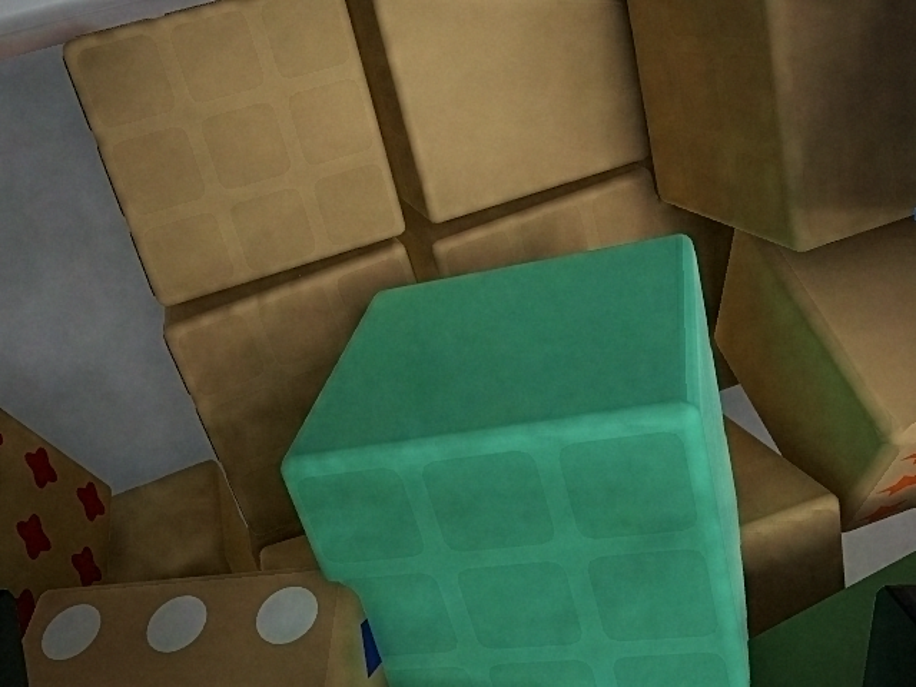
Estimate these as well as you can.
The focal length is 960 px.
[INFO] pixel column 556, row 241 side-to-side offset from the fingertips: Right: 2.3 cm.
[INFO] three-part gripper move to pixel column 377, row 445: Left: 1.0 cm, up: 0.4 cm and forward: 3.9 cm.
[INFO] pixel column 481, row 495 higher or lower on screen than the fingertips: Higher.
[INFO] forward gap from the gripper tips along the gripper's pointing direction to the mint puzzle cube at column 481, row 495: 3.6 cm.
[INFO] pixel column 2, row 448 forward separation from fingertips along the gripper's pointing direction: 10.5 cm.
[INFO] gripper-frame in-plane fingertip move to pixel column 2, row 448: Left: 9.5 cm and down: 2.3 cm.
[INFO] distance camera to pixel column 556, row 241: 21.3 cm.
